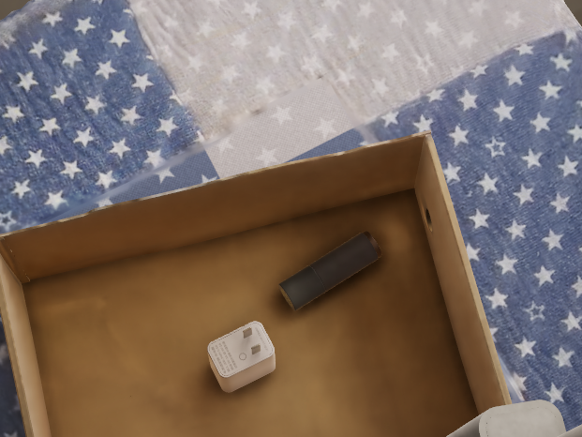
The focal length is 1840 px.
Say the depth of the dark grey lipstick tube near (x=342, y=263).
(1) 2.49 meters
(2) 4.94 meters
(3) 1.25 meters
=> (3) 1.25 meters
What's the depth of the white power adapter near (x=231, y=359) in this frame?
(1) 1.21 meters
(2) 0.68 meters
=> (1) 1.21 meters
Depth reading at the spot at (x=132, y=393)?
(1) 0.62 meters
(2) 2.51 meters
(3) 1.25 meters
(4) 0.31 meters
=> (3) 1.25 meters
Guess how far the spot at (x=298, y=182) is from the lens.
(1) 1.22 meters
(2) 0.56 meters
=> (1) 1.22 meters
